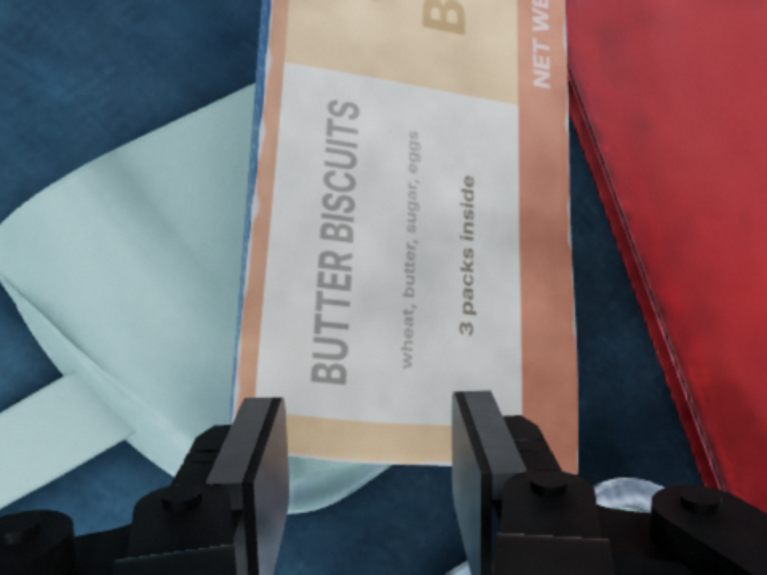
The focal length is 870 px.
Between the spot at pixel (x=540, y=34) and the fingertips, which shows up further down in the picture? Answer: The fingertips.
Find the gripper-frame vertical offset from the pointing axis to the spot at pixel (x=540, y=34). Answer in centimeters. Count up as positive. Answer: 7.8
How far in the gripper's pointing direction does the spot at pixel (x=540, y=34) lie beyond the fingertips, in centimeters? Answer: 12.4
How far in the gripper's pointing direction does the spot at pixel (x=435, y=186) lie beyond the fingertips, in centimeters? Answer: 9.3
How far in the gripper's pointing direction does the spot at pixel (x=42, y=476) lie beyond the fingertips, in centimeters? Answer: 9.2
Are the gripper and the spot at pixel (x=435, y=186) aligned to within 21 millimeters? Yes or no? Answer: No.
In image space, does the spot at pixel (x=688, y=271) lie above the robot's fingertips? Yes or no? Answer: Yes.
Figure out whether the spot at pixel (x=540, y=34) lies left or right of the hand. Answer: right
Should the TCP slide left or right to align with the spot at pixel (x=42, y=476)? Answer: left
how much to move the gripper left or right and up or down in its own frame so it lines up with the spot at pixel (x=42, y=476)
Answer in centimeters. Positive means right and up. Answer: -9.3, -4.5
